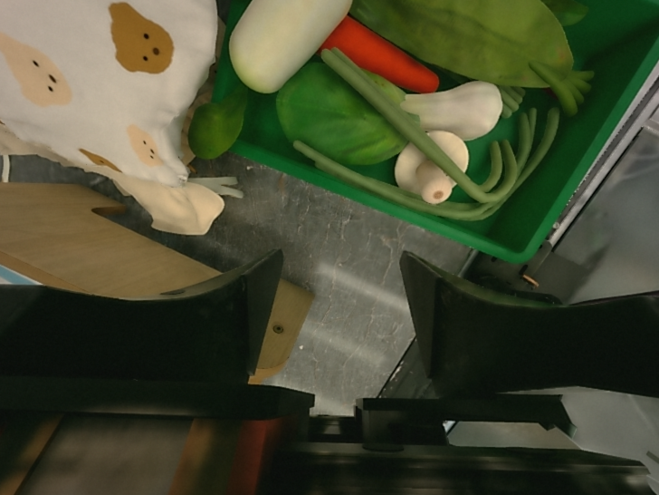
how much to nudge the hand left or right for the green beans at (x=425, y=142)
Right 78 millimeters.
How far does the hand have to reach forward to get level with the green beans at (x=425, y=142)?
116 millimeters.
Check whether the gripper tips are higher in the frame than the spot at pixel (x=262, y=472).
Yes.
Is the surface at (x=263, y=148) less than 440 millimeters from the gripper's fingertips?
Yes.
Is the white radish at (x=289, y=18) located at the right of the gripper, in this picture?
No.
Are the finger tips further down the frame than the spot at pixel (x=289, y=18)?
Yes.
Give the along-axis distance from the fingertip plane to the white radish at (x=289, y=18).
160 millimeters.
